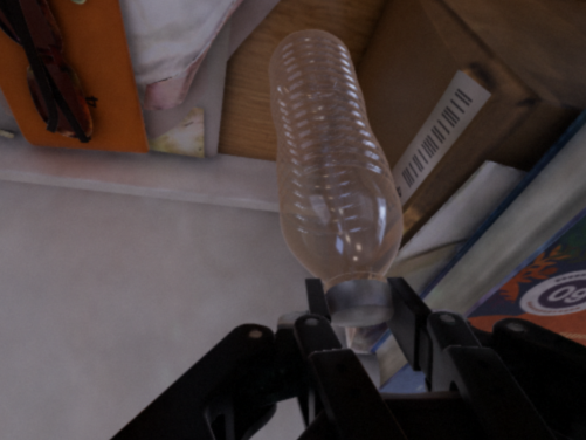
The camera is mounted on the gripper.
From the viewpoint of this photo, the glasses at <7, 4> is 19.9 centimeters away.
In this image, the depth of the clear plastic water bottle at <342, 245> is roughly 15.6 centimeters.
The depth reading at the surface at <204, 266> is 31.9 centimeters.
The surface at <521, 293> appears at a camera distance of 16.3 centimeters.
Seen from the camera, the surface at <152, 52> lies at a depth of 25.7 centimeters.
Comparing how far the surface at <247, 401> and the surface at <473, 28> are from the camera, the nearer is the surface at <247, 401>.
